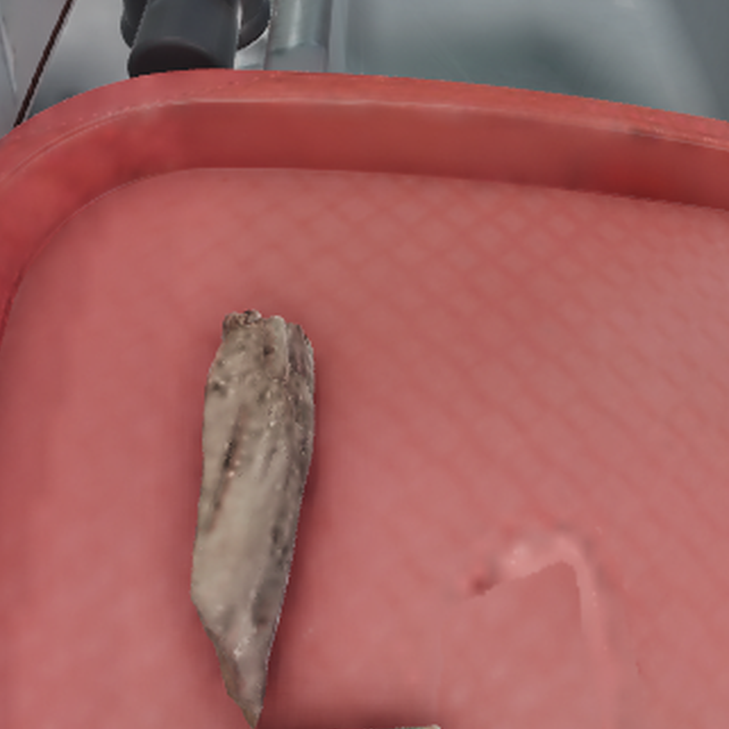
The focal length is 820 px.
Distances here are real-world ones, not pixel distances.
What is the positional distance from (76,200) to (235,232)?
0.04m

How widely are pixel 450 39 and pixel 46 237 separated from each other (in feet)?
0.68

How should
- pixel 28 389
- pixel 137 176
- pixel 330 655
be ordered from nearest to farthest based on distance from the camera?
1. pixel 330 655
2. pixel 28 389
3. pixel 137 176

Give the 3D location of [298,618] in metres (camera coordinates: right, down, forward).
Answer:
(-0.011, 0.043, 0.133)

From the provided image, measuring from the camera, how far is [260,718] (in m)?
0.12

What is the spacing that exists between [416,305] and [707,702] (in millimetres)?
95

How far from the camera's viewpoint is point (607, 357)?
0.16 metres

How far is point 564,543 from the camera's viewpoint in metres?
0.14

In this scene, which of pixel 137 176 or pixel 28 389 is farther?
pixel 137 176

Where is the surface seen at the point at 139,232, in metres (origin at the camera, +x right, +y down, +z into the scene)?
(-0.048, -0.029, 0.173)

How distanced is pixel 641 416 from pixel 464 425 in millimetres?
37

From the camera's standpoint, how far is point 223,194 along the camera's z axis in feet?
0.59

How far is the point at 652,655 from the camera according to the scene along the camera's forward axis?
134 millimetres

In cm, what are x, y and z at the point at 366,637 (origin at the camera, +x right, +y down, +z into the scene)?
(0.1, 4.6, 13.2)

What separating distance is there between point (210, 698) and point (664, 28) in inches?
12.92

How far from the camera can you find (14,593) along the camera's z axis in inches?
5.17

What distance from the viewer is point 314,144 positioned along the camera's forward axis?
0.18 meters

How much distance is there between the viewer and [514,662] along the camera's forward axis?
0.432 ft

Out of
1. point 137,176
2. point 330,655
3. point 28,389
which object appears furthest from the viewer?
point 137,176

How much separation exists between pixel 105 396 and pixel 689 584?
11.6 centimetres

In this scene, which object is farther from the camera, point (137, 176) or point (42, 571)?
point (137, 176)

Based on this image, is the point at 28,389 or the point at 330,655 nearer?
the point at 330,655

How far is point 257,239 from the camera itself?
0.17 m
